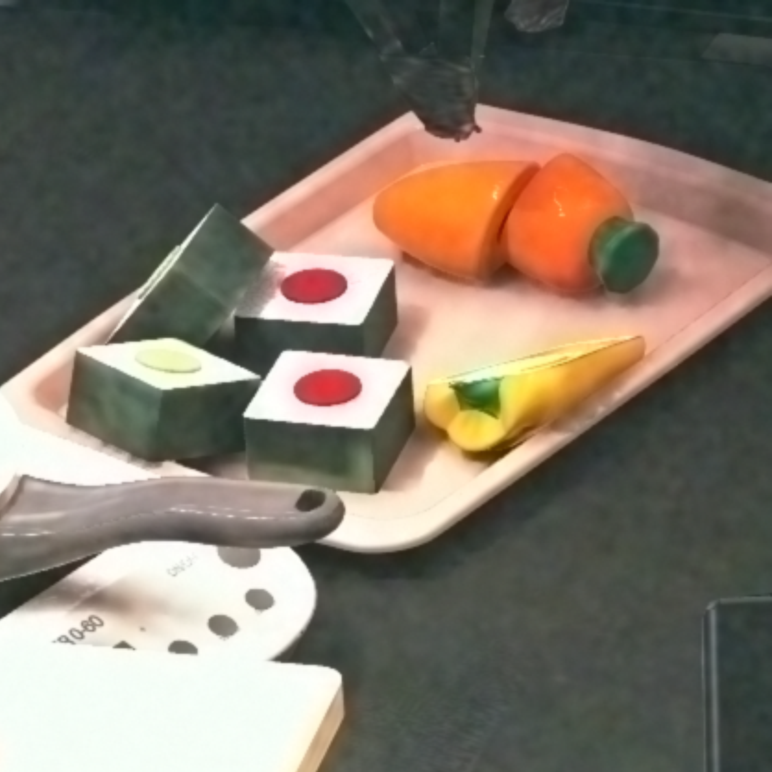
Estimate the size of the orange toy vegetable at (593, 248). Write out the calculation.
Real size ≈ 4.1 cm
Edges: (520, 193), (640, 283)
Apparent size = sqrt((640 - 520)^2 + (283 - 193)^2) = 150 px
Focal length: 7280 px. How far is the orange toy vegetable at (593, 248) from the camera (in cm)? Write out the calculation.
Distance from the camera = focal length * real size / apparent size = 7280 * 4.1 / 150 = 199.0 cm
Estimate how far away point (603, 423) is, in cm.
197.0
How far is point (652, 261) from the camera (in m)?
2.01
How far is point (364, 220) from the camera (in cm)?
207.4
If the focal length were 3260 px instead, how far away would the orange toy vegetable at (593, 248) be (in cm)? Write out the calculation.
Distance from the camera = focal length * real size / apparent size = 3260 * 4.1 / 150 = 89.1 cm
